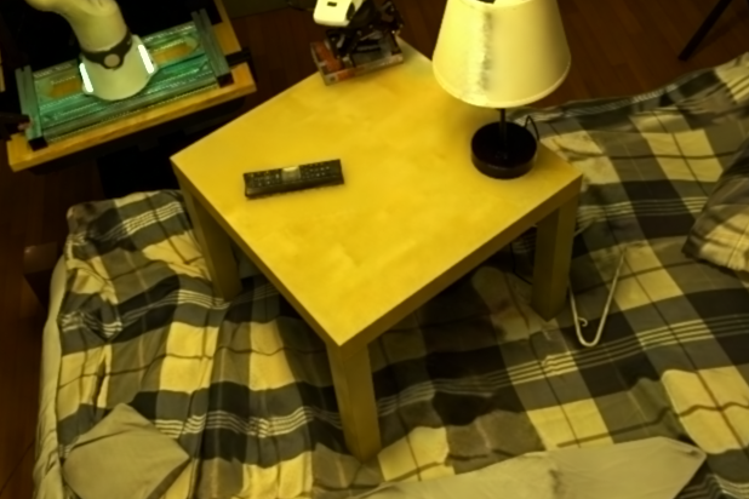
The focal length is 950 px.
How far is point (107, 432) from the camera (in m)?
1.873
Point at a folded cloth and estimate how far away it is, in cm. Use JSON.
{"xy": [104, 472], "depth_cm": 181.0}
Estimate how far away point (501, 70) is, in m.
1.475
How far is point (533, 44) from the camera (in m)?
1.457
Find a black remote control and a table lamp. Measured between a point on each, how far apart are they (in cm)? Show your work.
Black remote control: at (329, 176), depth ≈ 173.7 cm
Table lamp: at (487, 52), depth ≈ 146.4 cm
Difference across the image ≈ 31.0 cm
Depth difference = 173.7 - 146.4 = 27.3 cm
Straight-line distance = sqrt(difference across the image^2 + depth difference^2) = sqrt(31.0^2 + 27.3^2) = 41.3 cm
